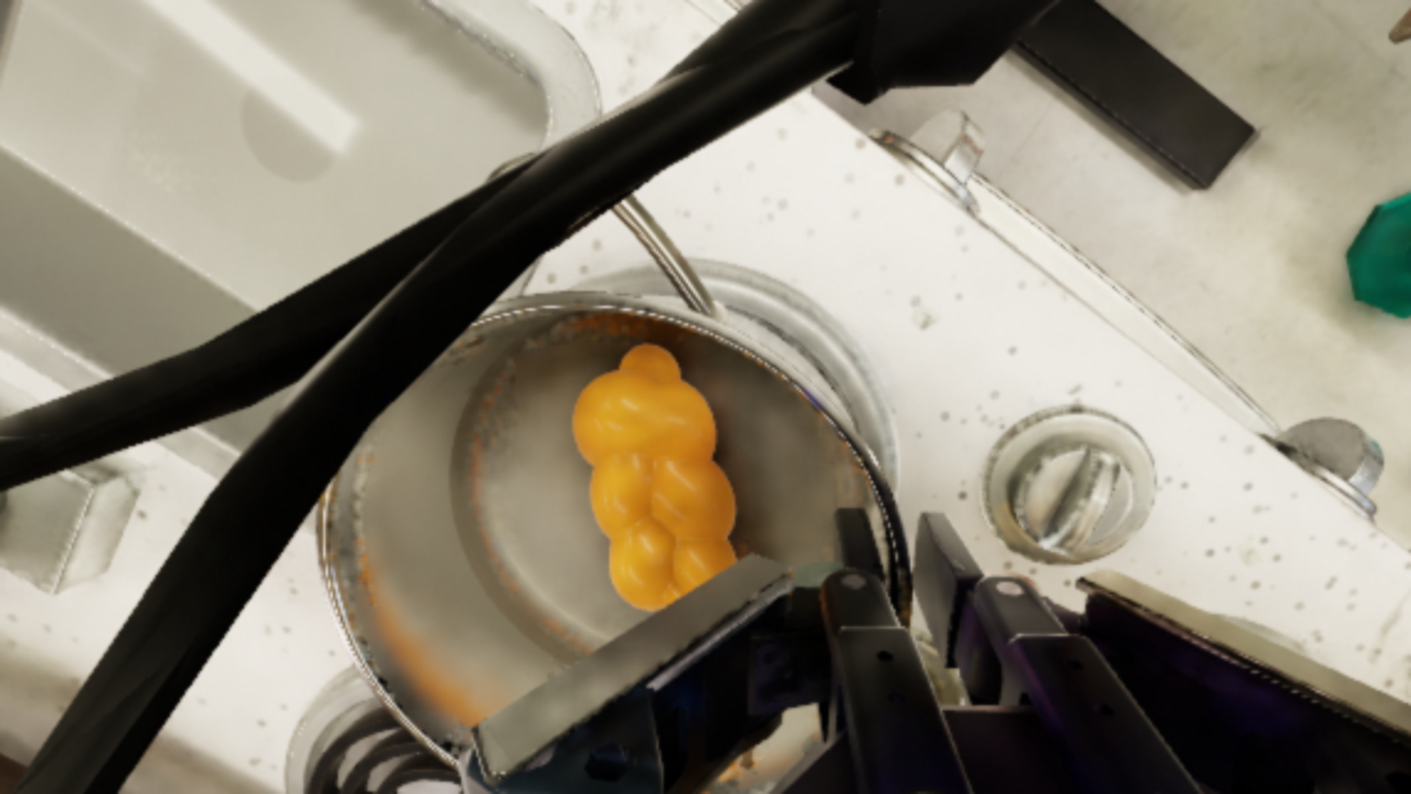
The hob knob at (1076,499) has a width of 3.5 cm.
From the lens, the oven knob at (1340,437) is about 25.4 cm away.
The 3D distance between the hob knob at (1076,499) and the oven knob at (1340,437) comes to 13.8 cm.
